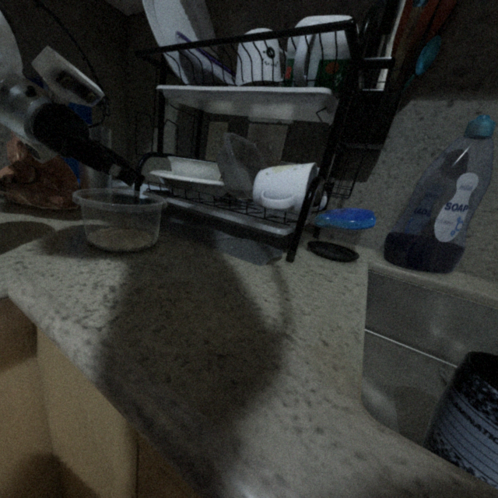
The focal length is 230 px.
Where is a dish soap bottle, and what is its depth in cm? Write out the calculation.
Pixel: (457, 177)
Endpoints: (415, 270), (464, 136)
Apparent span = sqrt((464 - 415)^2 + (270 - 136)^2) = 143 px
True span: about 24.7 cm
Depth = focal length * true span / apparent span = 230 * 24.7 / 143 = 39.7 cm
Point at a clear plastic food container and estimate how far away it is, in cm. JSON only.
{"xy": [135, 211], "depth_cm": 32.2}
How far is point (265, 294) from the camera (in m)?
0.30
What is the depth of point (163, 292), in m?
0.27
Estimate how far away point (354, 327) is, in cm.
25.6
